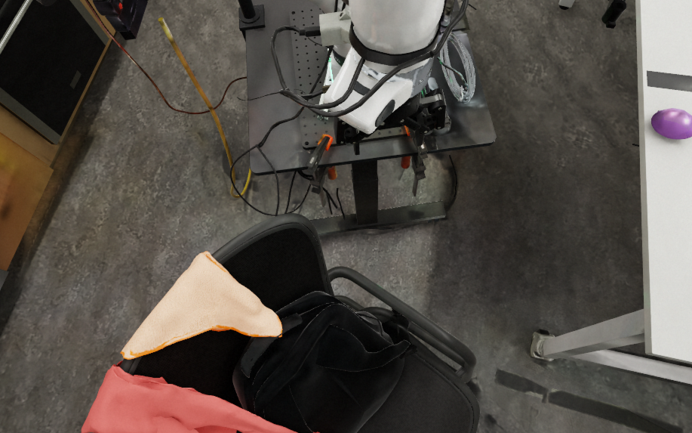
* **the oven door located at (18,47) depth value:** 1614 mm.
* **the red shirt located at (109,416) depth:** 668 mm.
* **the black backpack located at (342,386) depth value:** 939 mm.
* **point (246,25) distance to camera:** 1216 mm.
